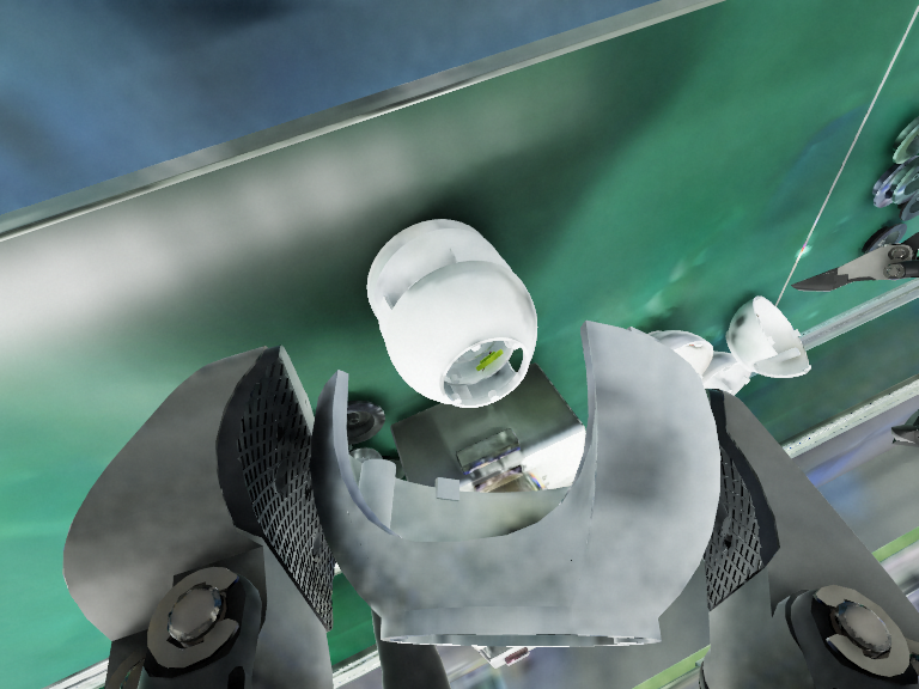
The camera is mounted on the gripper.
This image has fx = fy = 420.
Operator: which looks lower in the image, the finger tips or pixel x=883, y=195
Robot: the finger tips
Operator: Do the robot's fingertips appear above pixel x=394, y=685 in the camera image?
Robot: yes
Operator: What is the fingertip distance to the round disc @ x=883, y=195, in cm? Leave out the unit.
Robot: 43.2
